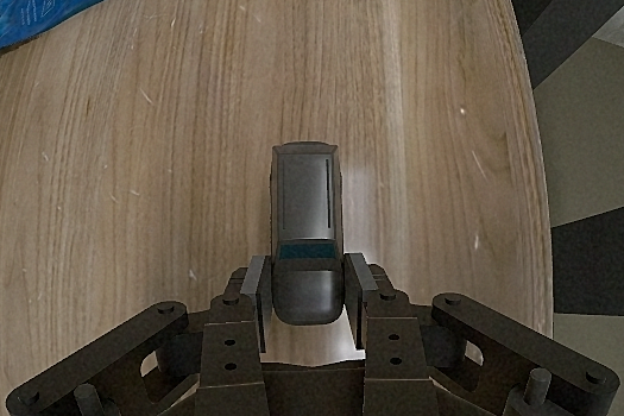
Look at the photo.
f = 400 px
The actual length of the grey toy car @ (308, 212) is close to 3 in.
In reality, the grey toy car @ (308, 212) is 1 in wide.
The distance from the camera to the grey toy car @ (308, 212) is 6 in.
